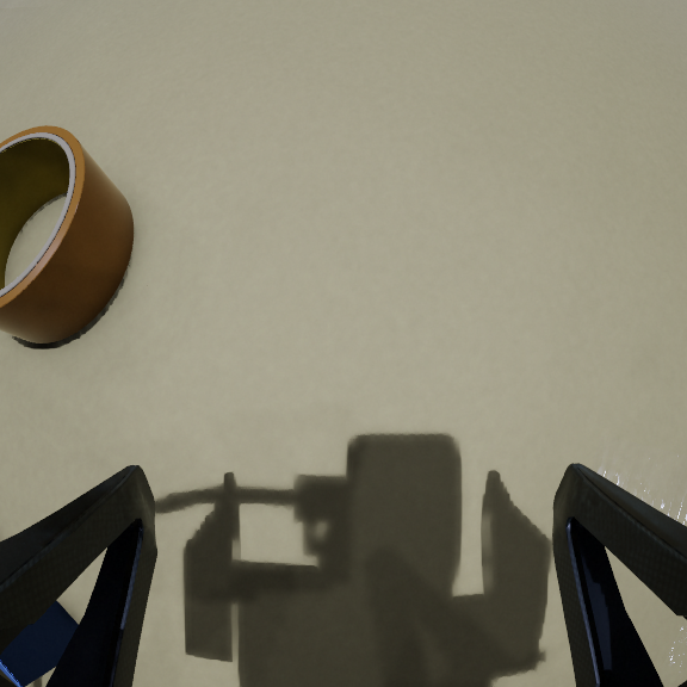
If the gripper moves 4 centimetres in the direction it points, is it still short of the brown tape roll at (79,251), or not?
Yes.
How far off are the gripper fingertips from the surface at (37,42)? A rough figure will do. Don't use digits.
Forty centimetres.
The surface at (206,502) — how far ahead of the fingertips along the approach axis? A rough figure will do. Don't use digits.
Five centimetres.
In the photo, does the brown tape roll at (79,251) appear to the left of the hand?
Yes.
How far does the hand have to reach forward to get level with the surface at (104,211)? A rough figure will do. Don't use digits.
Ten centimetres.
